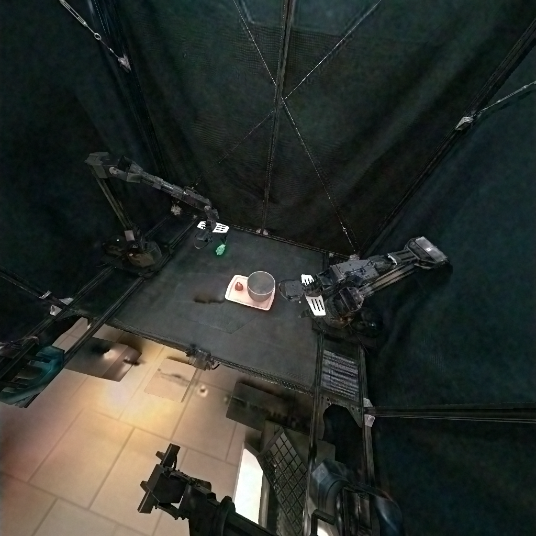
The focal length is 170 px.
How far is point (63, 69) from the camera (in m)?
0.521
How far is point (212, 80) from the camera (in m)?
0.657
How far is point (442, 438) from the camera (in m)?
0.389
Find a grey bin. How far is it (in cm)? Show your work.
Pixel: (261, 281)
Endpoints: (260, 271), (260, 302)
Size in pixels = 302 - 271 = 31 px
True size ~ 13.9 cm
Depth = focal length * true size / size in pixels = 170 * 13.9 / 31 = 76.2 cm
